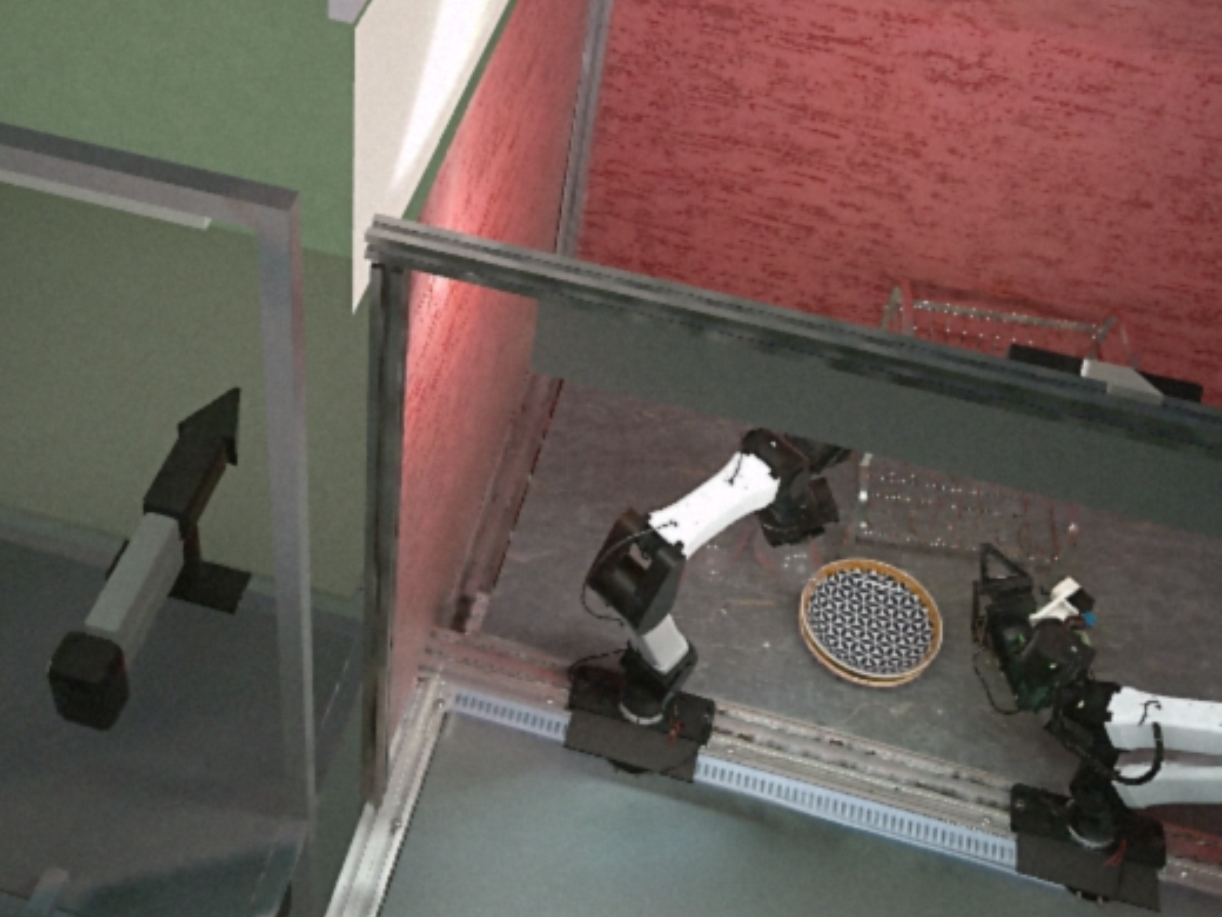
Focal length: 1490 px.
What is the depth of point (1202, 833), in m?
2.00
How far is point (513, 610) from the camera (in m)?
2.19
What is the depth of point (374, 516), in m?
1.53
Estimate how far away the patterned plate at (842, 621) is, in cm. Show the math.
Actual span ≈ 19.8 cm
Edges: (803, 618), (939, 618)
Apparent span = 939 − 803 = 136 px
Distance from the camera = focal length × actual span / apparent span = 1490 × 19.8 / 136 = 216.9 cm
